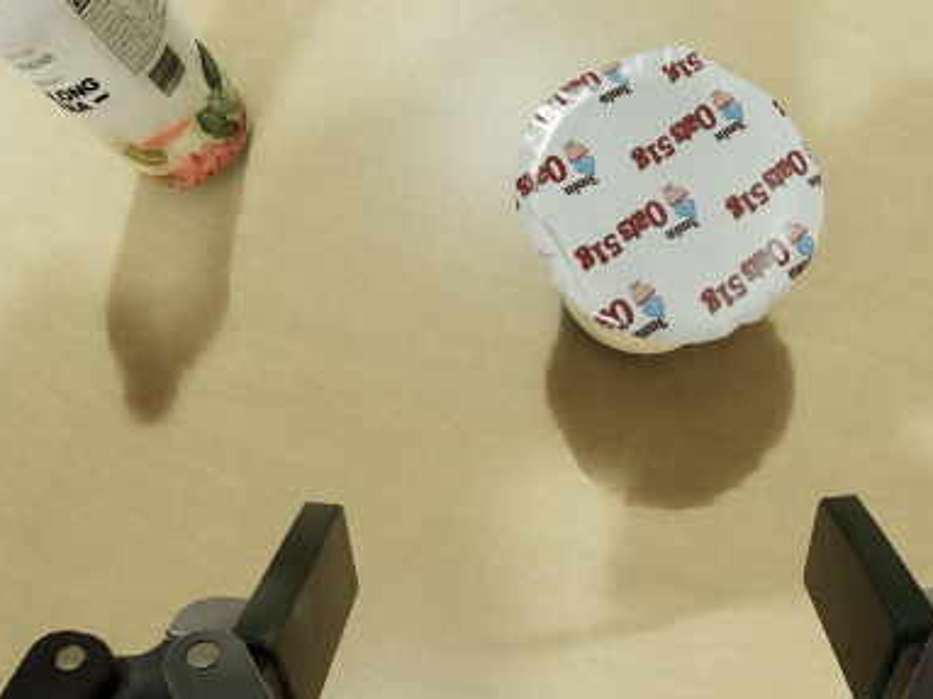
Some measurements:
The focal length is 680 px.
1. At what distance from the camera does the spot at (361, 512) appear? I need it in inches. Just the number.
10.1
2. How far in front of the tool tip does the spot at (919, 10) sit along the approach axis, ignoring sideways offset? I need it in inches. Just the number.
9.6
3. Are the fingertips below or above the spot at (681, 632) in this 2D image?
above
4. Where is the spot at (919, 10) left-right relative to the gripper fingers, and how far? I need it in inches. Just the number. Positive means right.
+7.9
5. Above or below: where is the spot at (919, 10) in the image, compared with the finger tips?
above
